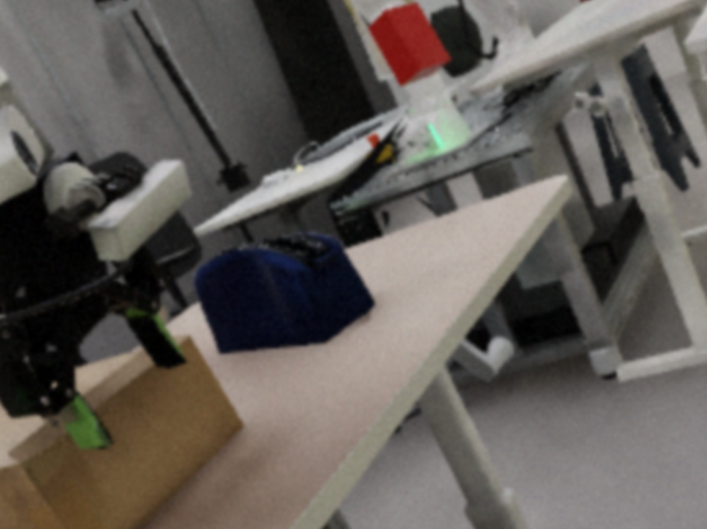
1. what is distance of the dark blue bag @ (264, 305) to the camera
roughly 984 mm
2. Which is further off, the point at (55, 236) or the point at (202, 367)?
the point at (202, 367)
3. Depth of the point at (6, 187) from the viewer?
roughly 550 mm
